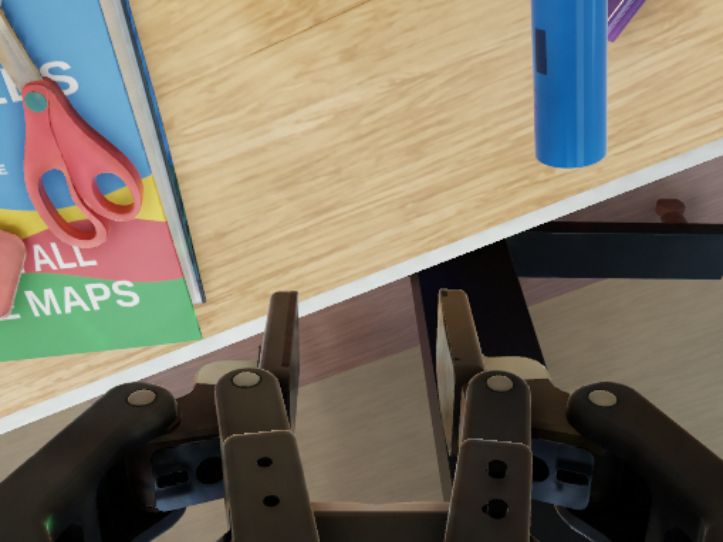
does the camera sit more than 20 cm from the red scissors at pixel (63, 148)
Yes
How much distance separates the camera from the point at (568, 541)? Tell me briefly.
I'd say 80.8 cm.
Who is nearer to the camera, the blue marker at pixel (560, 40) or the point at (708, 436)? Tell me briefly.
The blue marker at pixel (560, 40) is the nearer one.
What's the camera's distance to the point at (262, 166)? Tell me briefly.
I'd estimate 43.2 cm.
